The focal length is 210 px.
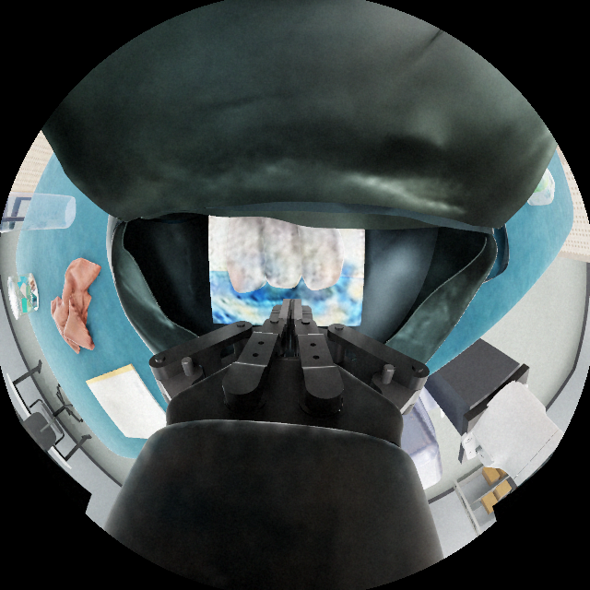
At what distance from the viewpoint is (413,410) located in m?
0.327

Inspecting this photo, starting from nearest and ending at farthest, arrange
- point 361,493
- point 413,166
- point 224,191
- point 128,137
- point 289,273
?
1. point 361,493
2. point 128,137
3. point 413,166
4. point 224,191
5. point 289,273

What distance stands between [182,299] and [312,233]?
142 millimetres

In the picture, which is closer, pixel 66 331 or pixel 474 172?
pixel 474 172

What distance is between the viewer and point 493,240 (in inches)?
4.11

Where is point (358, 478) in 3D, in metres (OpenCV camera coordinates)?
(0.009, 0.026, 0.020)

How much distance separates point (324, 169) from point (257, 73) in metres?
0.051

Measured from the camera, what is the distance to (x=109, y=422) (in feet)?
0.903

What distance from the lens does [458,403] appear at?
272 mm

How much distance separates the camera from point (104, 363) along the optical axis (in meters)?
0.231

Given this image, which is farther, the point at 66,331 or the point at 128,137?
the point at 66,331

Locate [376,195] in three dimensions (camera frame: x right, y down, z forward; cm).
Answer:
(4.2, -5.1, 9.4)

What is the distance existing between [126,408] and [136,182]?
0.383 metres

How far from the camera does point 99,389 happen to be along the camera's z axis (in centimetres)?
24.5

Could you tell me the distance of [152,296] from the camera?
13.9 cm

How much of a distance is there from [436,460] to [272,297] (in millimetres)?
398

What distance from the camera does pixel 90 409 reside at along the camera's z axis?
0.903 feet
